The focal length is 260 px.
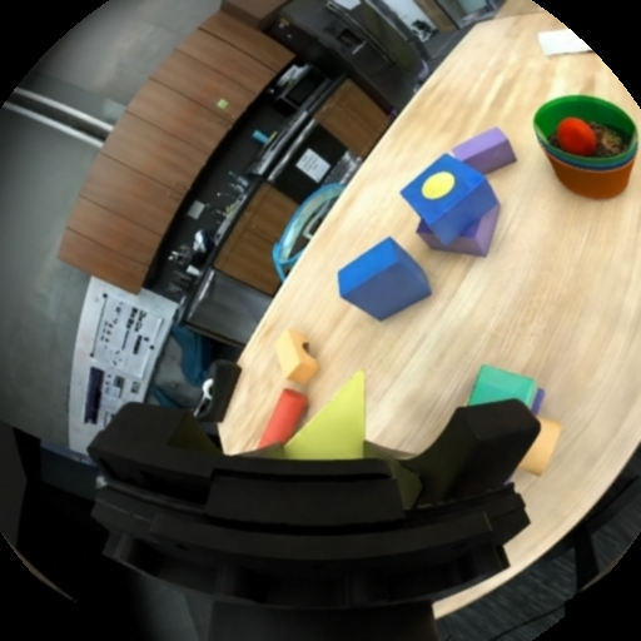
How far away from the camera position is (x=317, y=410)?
13.74 inches

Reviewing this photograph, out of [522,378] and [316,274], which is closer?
[522,378]

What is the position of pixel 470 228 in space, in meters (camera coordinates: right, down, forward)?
(0.149, -0.092, 0.223)

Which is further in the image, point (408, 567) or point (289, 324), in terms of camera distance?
point (289, 324)

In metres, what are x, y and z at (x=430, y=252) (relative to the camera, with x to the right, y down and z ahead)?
(0.135, -0.084, 0.299)

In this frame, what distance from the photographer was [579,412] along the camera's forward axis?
0.126 metres

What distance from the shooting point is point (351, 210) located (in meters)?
0.467

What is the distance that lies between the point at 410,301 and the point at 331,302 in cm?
15.2

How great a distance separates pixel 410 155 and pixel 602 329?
0.409 meters

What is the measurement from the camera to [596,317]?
134 mm

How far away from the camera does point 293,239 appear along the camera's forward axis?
83.9cm

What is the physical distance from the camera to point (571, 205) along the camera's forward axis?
0.166 meters

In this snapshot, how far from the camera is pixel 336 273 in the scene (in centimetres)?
43.0

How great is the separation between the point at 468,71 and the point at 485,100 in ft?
0.591

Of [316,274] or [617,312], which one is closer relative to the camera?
[617,312]

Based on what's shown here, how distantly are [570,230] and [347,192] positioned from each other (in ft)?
1.405

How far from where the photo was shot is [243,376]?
0.552 m
